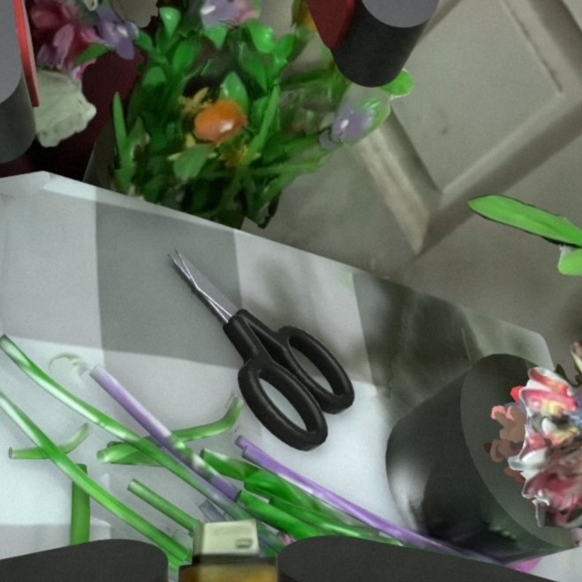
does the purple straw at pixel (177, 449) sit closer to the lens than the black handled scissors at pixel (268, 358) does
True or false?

true

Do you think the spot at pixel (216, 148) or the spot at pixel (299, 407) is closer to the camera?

the spot at pixel (299, 407)

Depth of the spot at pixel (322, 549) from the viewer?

19.5 cm

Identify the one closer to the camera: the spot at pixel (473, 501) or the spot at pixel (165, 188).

the spot at pixel (473, 501)

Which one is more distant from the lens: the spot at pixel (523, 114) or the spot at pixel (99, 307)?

the spot at pixel (523, 114)

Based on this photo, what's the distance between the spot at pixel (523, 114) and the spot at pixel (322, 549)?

50.2 cm

